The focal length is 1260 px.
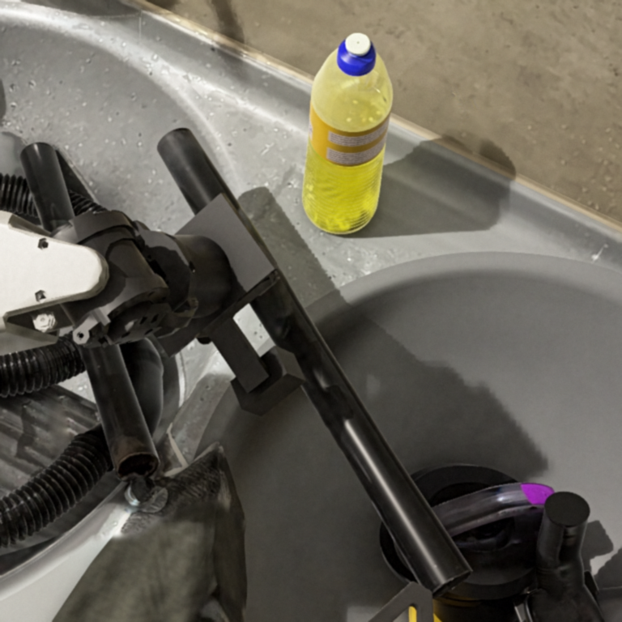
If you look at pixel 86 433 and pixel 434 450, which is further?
pixel 434 450

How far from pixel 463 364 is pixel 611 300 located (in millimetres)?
153

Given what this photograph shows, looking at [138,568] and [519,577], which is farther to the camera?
[519,577]

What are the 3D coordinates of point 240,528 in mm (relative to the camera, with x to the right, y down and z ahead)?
(-58, 182, 1053)

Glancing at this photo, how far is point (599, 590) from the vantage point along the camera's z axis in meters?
1.094

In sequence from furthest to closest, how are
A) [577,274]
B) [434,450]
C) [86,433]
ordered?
1. [434,450]
2. [577,274]
3. [86,433]

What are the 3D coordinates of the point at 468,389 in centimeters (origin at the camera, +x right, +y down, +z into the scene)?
(14.7, 7.3, 117.9)

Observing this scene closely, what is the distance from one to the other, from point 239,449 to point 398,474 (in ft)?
0.678

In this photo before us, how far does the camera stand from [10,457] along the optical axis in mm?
1049

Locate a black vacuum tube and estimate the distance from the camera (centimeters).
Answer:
(326, 385), 90.5 centimeters

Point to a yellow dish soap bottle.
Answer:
(356,120)

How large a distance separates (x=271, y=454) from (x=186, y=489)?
136mm

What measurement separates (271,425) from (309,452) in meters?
0.070

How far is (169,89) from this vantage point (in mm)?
1151

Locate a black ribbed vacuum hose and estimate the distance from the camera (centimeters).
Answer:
[78,473], 98.7 centimeters

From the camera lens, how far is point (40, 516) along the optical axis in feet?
3.163

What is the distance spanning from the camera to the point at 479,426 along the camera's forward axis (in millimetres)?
1193

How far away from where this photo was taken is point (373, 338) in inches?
44.03

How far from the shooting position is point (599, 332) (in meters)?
1.116

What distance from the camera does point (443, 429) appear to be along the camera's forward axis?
1.191 metres
